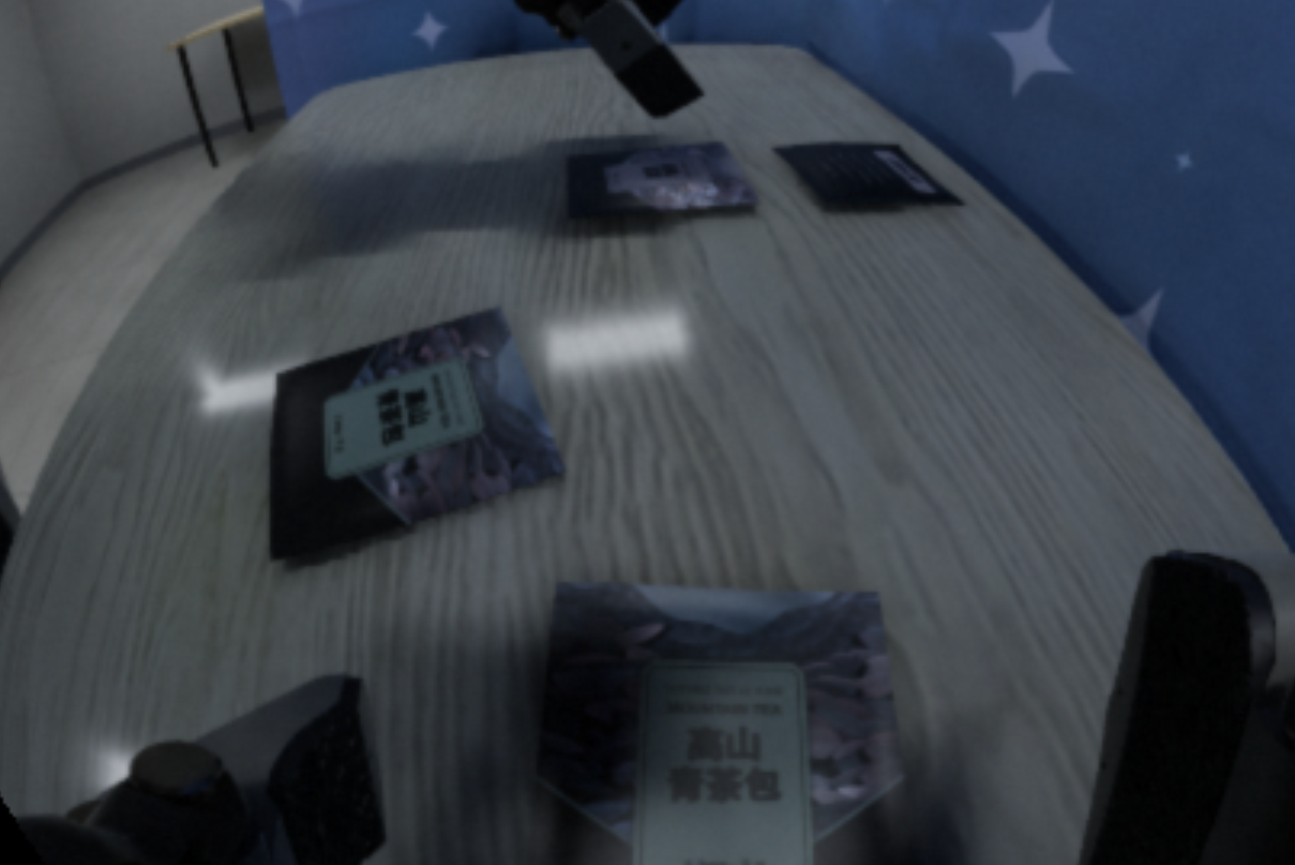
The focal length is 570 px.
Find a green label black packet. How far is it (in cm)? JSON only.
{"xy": [782, 750], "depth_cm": 10.1}
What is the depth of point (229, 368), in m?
0.172
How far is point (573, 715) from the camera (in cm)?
10.4
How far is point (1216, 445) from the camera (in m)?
0.173
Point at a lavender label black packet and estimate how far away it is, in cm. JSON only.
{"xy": [631, 178], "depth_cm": 27.2}
